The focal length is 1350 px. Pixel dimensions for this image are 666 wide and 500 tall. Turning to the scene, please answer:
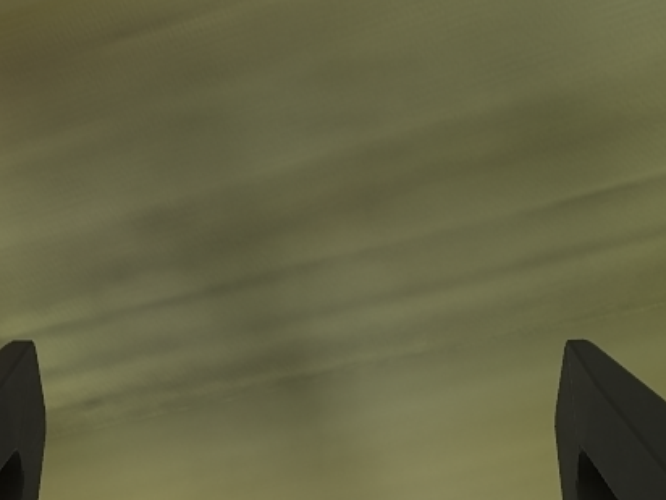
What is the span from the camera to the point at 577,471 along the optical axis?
16.0cm

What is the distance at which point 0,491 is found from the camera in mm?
158

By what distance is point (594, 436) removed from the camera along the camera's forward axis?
15.1 centimetres

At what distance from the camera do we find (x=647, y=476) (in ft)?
0.431

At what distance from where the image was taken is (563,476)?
0.168 meters

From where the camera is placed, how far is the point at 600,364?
15.6 cm

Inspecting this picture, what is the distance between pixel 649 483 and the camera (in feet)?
0.429

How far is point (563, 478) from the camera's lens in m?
0.168
